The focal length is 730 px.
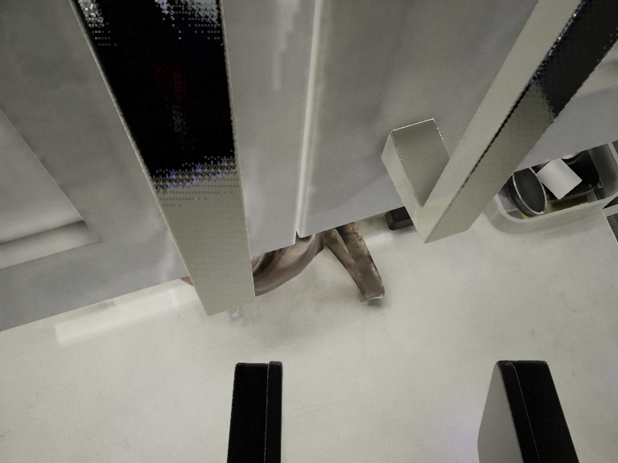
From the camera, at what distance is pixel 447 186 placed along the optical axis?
0.528ft

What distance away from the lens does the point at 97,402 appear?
736 millimetres

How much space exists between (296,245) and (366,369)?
17.9 centimetres

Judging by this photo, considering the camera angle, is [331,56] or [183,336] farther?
[183,336]

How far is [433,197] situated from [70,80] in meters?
0.088

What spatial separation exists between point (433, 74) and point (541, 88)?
0.178 feet

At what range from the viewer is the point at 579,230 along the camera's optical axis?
0.820 m

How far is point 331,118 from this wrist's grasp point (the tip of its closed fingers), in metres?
0.081

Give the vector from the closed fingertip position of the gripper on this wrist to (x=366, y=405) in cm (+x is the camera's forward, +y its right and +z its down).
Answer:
(63.7, 4.7, 15.4)

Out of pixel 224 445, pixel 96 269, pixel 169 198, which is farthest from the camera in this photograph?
pixel 224 445

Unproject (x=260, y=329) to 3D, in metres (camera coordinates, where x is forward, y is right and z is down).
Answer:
(0.767, -0.051, 0.104)

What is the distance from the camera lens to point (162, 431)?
0.730 metres

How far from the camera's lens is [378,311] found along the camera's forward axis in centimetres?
77.9

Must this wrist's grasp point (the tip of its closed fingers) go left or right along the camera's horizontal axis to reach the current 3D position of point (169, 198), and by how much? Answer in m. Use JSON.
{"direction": "left", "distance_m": 0.032}

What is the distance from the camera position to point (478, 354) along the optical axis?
0.770 metres

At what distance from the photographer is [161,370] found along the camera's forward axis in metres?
0.749

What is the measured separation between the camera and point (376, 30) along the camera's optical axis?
141mm

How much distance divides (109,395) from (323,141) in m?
0.622

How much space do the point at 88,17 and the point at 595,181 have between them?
2.749ft

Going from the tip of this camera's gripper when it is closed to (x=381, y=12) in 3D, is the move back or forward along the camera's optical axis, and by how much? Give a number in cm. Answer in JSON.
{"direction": "forward", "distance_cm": 2.6}

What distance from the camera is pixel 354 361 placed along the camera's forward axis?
761 millimetres

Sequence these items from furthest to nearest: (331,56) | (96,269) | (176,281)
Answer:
(176,281)
(96,269)
(331,56)

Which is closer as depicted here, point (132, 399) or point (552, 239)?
point (132, 399)

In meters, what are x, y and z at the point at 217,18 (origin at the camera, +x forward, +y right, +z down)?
(0.069, -0.009, -0.020)

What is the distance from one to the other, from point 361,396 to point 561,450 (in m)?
0.675

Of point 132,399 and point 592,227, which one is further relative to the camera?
point 592,227

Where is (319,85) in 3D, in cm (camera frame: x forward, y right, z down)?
(15.5, 0.2, -3.1)
